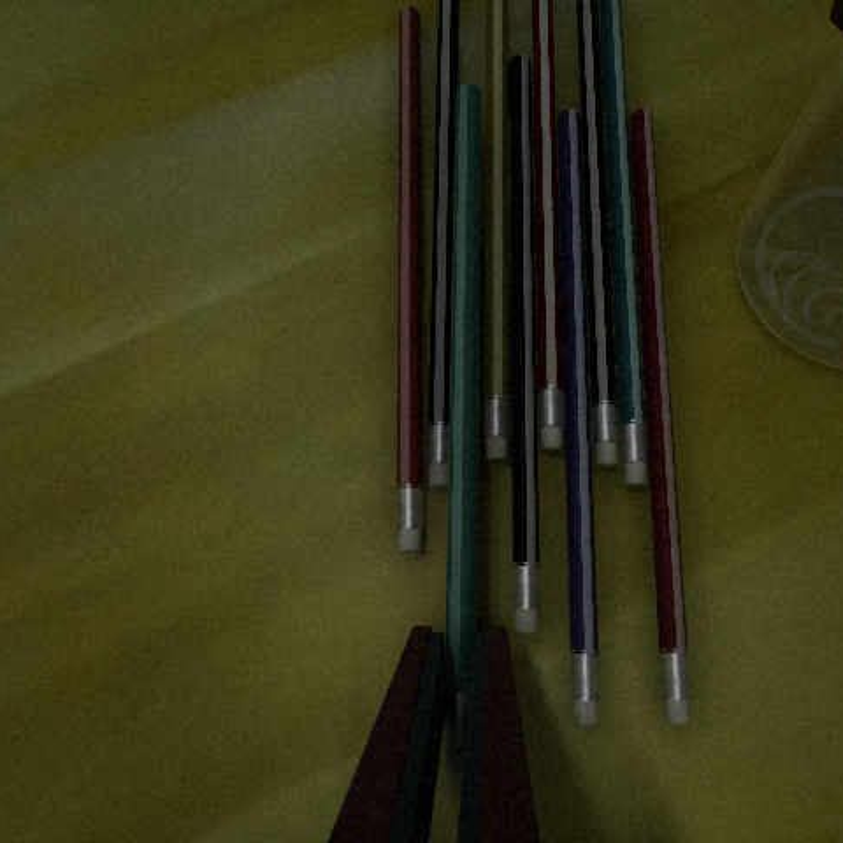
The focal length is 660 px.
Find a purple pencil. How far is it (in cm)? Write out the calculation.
Location: (582, 525)
Edge pixels: (571, 109), (586, 726)
Apparent span = √((586 − 571)² + (726 − 109)²) = 617 px
True span ≈ 18.1 cm
Distance from the camera = focal length × true span / apparent span = 660 × 18.1 / 617 = 19.4 cm
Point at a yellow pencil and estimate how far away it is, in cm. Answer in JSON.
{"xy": [497, 336], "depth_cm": 19.2}
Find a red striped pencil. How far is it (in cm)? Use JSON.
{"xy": [547, 162], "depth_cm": 20.7}
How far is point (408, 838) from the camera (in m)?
0.094
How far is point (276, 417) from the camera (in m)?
0.193
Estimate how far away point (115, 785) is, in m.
0.167
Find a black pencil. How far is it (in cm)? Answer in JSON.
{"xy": [525, 424], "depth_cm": 18.4}
